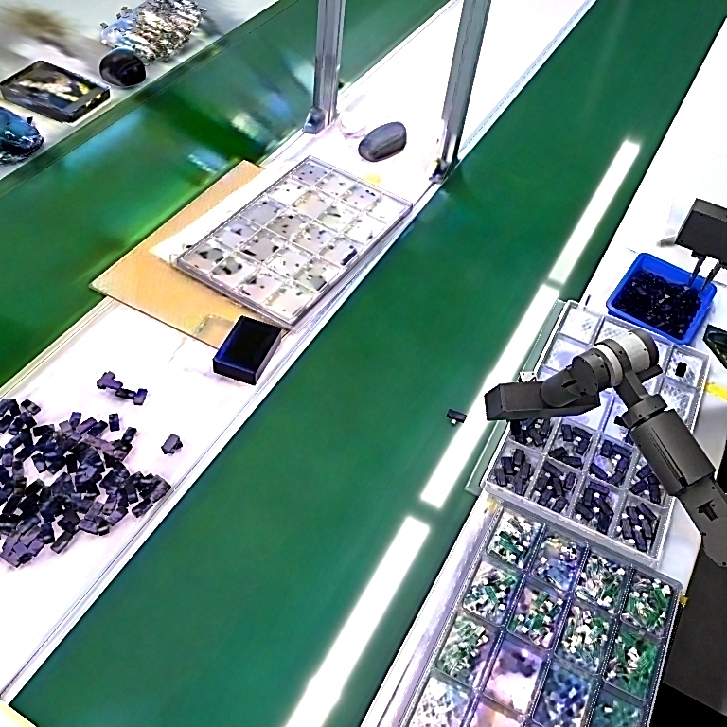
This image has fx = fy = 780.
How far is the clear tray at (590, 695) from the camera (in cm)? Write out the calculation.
Physical size ~ 30.8 cm
Edge pixels: (442, 611), (653, 708)
Apparent size = sqrt((653 - 442)**2 + (708 - 611)**2) = 232 px
Distance from the camera = focal length * physical size / apparent size = 780 * 30.8 / 232 = 103.6 cm
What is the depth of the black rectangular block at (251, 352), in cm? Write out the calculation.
Physical size ~ 8.9 cm
Edge pixels: (226, 337), (268, 362)
Apparent size = sqrt((268 - 226)**2 + (362 - 337)**2) = 49 px
Distance from the camera = focal length * physical size / apparent size = 780 * 8.9 / 49 = 141.7 cm
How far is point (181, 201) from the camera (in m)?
1.73
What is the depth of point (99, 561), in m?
1.16
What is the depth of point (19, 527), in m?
1.17
